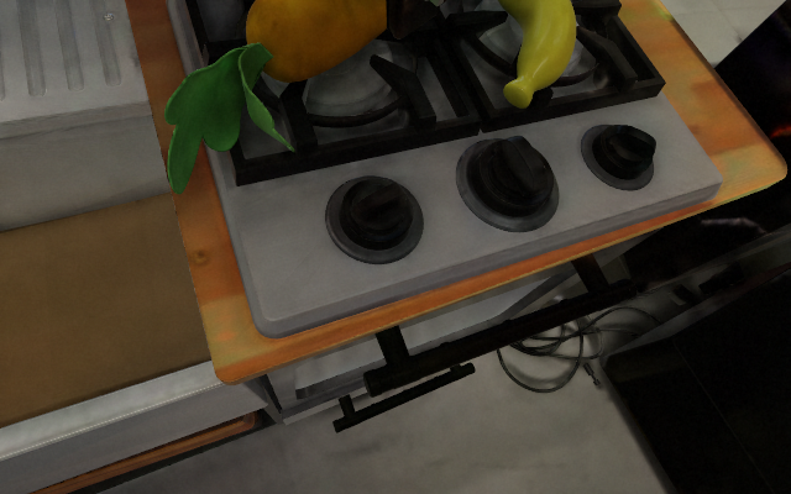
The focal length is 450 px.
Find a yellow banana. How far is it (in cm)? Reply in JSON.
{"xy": [550, 19], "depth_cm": 23.9}
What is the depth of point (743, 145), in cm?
32.6
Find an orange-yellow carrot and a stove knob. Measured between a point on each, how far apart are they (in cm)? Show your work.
Orange-yellow carrot: at (303, 25), depth ≈ 19.8 cm
Stove knob: at (380, 219), depth ≈ 21.5 cm
Gap in the image plane ≈ 9.0 cm
Depth gap = 21.5 - 19.8 = 1.7 cm
Total distance = √(gap in the image plane² + depth gap²) = √(9.0² + 1.7²) = 9.2 cm
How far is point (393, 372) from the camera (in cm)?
27.2
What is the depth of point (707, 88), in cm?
34.5
